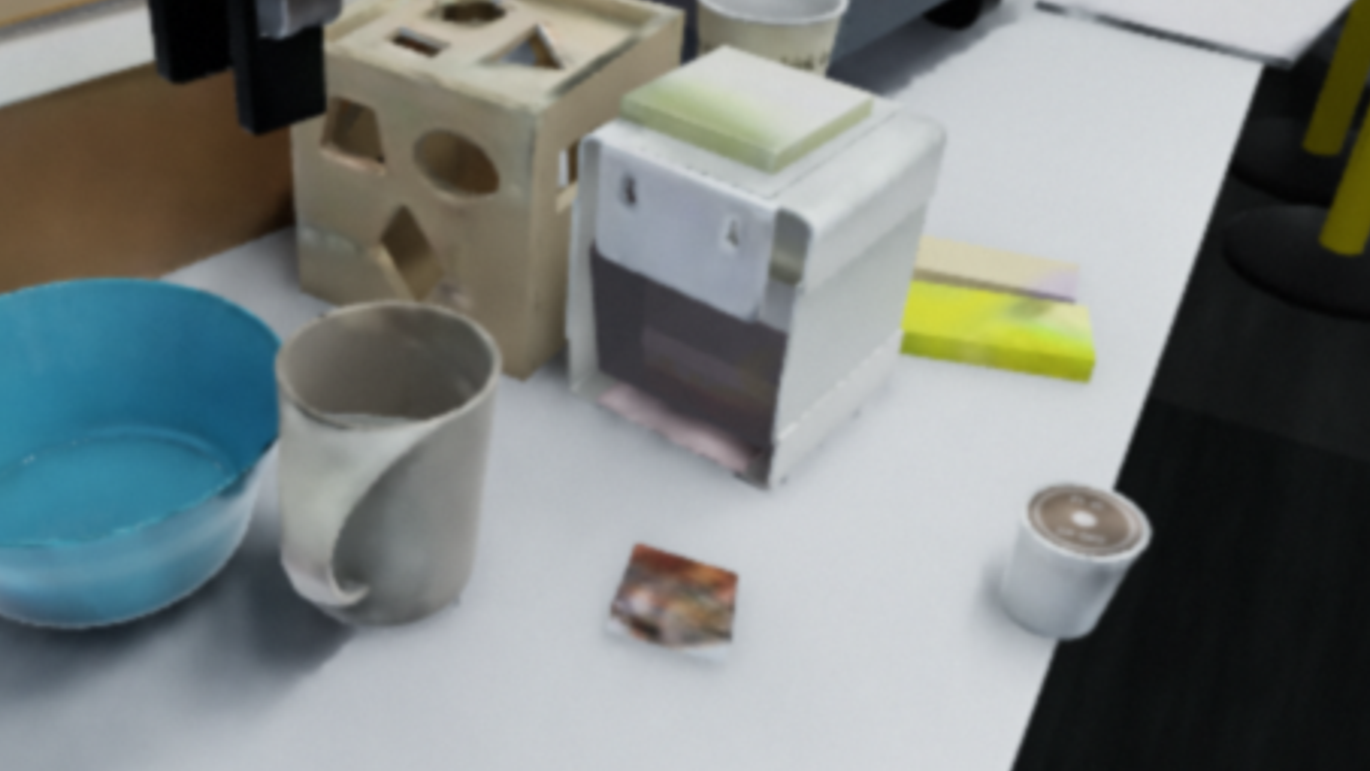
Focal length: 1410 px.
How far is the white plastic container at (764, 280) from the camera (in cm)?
66.4
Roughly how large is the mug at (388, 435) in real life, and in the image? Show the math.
True size ≈ 12.6 cm
Edge pixels: (388, 302), (388, 628)
Apparent size = 628 - 302 = 326 px
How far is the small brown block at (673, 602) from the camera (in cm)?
53.3
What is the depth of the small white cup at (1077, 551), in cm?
55.7
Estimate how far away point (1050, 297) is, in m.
0.747
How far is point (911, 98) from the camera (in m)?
0.966
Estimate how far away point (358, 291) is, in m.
0.723
